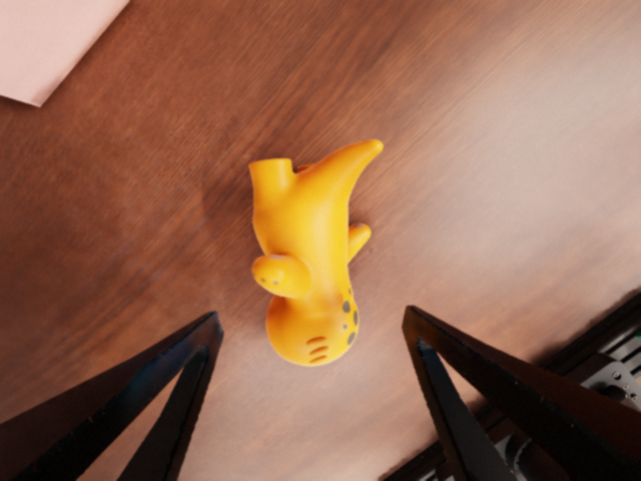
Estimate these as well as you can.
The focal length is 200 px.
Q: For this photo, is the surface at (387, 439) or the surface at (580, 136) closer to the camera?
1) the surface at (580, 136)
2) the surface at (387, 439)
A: 1) the surface at (580, 136)
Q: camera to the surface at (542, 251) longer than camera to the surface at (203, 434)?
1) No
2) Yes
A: 1) No
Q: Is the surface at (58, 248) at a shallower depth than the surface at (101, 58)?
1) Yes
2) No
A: 2) No
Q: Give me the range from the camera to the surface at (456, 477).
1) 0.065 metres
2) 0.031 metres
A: 1) 0.065 metres
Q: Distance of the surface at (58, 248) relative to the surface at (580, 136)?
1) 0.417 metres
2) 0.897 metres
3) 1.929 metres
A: 1) 0.417 metres
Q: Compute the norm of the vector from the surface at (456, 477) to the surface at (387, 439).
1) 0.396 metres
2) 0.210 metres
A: 2) 0.210 metres
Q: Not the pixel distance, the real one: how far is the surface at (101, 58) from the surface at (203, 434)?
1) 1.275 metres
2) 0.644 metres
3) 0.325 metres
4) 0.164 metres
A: 3) 0.325 metres
